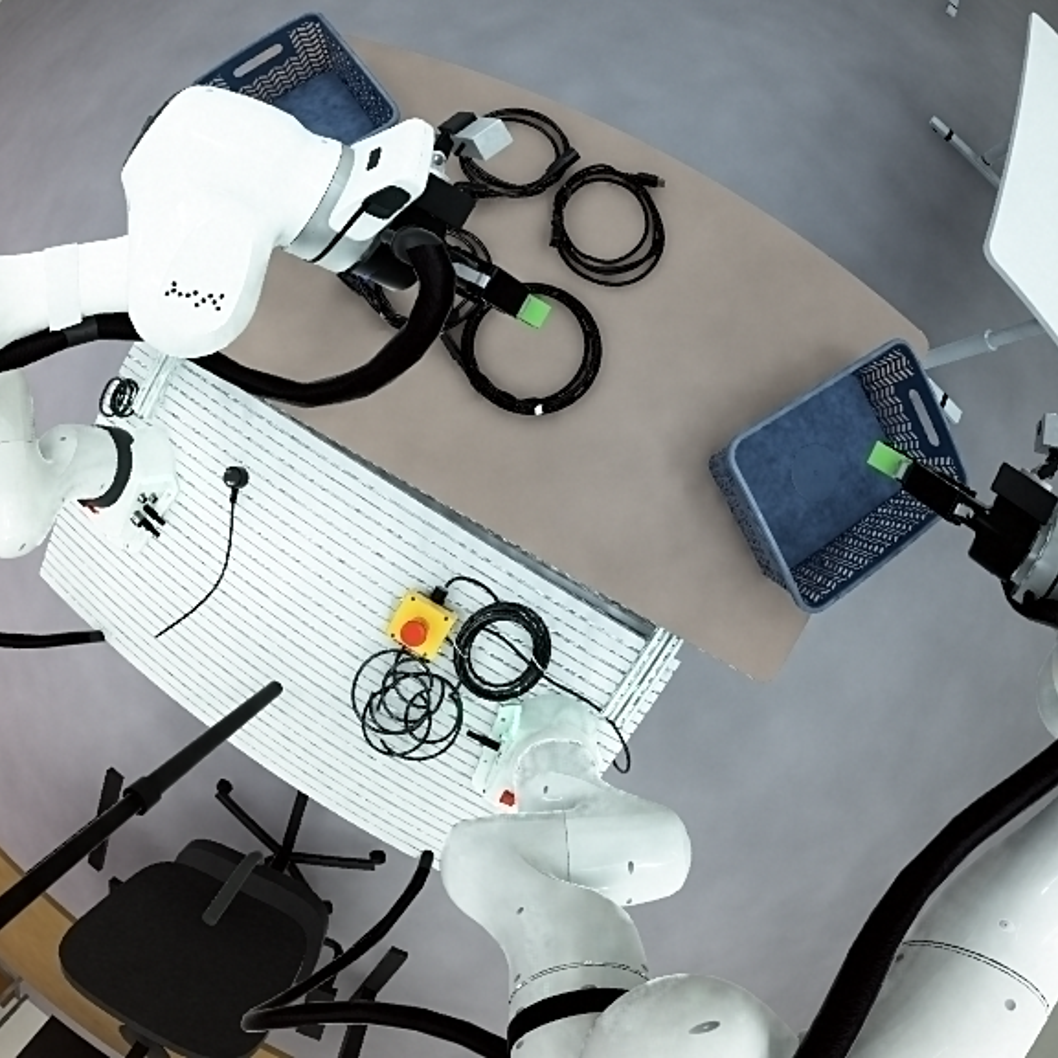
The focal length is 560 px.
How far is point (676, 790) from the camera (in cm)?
165.2
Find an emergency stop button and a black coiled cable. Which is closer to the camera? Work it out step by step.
Emergency stop button: pixel (416, 627), depth ~ 72.9 cm
Black coiled cable: pixel (474, 186), depth ~ 63.7 cm
Depths: 63.7 < 72.9
Closer to the camera: black coiled cable
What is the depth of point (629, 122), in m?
1.519
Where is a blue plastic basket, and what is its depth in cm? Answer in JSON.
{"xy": [781, 500], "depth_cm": 68.7}
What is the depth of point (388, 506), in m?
0.822
